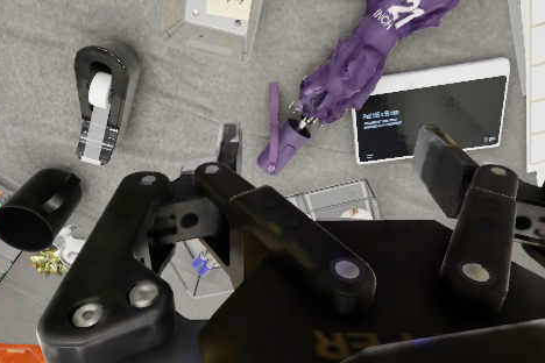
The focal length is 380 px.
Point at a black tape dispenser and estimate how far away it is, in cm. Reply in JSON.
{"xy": [107, 128], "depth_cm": 49.4}
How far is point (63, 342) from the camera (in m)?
0.065
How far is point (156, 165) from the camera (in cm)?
57.7
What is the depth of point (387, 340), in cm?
6.8
